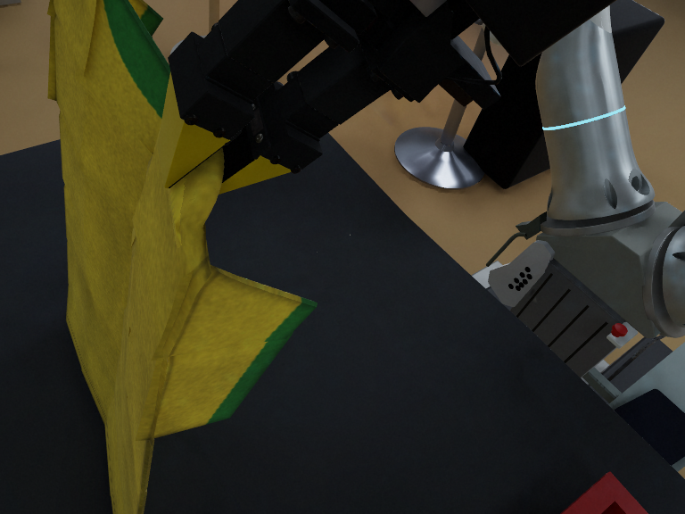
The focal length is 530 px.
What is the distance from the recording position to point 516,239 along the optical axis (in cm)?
200.3

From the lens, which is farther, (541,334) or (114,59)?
(541,334)

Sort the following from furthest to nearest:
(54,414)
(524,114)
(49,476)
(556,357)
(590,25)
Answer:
(524,114) > (590,25) > (556,357) > (54,414) > (49,476)

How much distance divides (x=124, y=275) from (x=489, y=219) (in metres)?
1.80

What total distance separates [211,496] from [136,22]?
0.46 metres

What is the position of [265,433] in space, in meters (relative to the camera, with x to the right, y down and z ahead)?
(-0.088, 0.201, 0.596)

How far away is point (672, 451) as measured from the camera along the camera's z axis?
36.81 inches

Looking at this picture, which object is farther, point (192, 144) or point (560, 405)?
point (560, 405)

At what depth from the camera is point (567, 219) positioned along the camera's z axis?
35.92 inches

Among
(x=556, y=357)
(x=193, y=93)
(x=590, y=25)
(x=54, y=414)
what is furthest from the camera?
(x=590, y=25)

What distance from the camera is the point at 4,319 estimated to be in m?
0.62

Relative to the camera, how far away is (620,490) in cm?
57.9

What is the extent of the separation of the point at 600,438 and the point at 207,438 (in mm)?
482

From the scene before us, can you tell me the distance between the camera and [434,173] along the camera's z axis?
6.883 ft

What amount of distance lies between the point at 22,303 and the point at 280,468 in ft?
1.24

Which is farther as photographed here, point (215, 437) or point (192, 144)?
point (215, 437)

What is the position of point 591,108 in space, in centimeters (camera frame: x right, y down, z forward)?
(38.6, -23.1, 85.2)

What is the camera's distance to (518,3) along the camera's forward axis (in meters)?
0.13

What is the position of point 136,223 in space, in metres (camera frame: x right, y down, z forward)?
(-0.100, -0.016, 0.250)

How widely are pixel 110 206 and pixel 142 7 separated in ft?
0.49

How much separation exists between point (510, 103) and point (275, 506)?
5.854 feet

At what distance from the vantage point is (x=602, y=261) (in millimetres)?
889

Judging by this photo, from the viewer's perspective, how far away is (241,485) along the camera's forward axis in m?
0.56
